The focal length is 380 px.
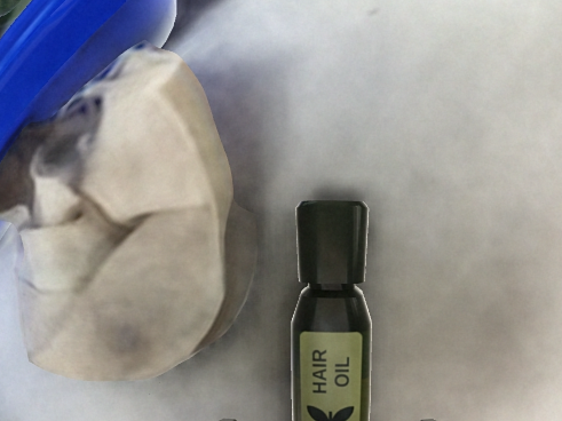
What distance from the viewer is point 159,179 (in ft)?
0.32

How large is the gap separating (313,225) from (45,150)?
0.288ft

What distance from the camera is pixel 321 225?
113 millimetres

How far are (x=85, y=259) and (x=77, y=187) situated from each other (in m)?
0.03

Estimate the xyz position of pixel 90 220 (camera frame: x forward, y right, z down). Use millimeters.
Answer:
(112, -60, 2)

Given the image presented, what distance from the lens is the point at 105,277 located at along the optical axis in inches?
4.41

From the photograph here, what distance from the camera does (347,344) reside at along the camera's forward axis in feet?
0.36

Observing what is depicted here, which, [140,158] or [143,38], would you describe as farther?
[143,38]

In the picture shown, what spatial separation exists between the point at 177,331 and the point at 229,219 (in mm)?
37

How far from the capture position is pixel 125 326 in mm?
109

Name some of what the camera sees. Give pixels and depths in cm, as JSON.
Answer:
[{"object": "crumpled cloth", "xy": [182, 257], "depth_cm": 10.3}, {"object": "green bottle", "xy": [343, 376], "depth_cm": 10.9}]

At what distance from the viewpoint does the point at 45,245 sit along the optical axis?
0.12 metres

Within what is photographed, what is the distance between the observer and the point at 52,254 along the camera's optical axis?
0.12 metres

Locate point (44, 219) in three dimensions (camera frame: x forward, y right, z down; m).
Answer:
(0.115, -0.081, 0.001)

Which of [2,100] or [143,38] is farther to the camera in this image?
[143,38]

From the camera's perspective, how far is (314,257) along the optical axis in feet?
0.37

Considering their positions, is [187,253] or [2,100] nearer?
[2,100]

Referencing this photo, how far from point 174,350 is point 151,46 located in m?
0.09
